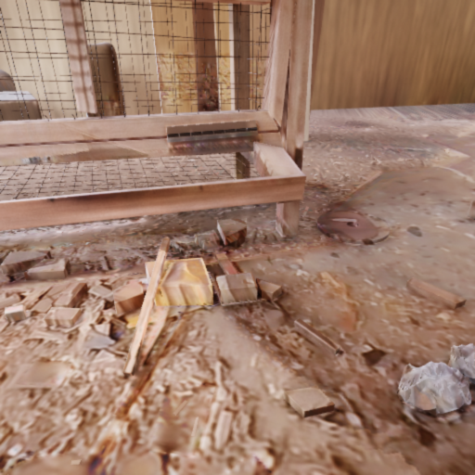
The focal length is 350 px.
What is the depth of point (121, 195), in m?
0.332
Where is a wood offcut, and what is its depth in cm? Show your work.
Position in the image: (228, 234)
Endpoints: (218, 232), (246, 230)
Size in the image = √((246 - 218)² + (232 - 230)²) = 28 px
Physical size ≈ 3.6 cm
Depth = focal length · physical size / size in the image = 350 · 3.6 / 28 = 45.0 cm
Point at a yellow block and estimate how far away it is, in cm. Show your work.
Position in the image: (198, 284)
Endpoints: (159, 282), (211, 281)
Size in the image = √((211 - 159)² + (282 - 281)²) = 52 px
Physical size ≈ 5.0 cm
Depth = focal length · physical size / size in the image = 350 · 5.0 / 52 = 33.7 cm
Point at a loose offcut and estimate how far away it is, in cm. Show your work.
Position in the image: (314, 397)
Endpoints: (290, 405), (329, 398)
Size in the image = √((329 - 290)² + (405 - 398)²) = 40 px
Physical size ≈ 2.8 cm
Depth = focal length · physical size / size in the image = 350 · 2.8 / 40 = 24.5 cm
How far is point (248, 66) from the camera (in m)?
0.553
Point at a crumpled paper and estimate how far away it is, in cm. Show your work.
Position in the image: (442, 397)
Endpoints: (398, 388), (469, 388)
Size in the image = 469 - 398 = 71 px
Physical size ≈ 4.9 cm
Depth = focal length · physical size / size in the image = 350 · 4.9 / 71 = 24.2 cm
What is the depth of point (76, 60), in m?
0.333
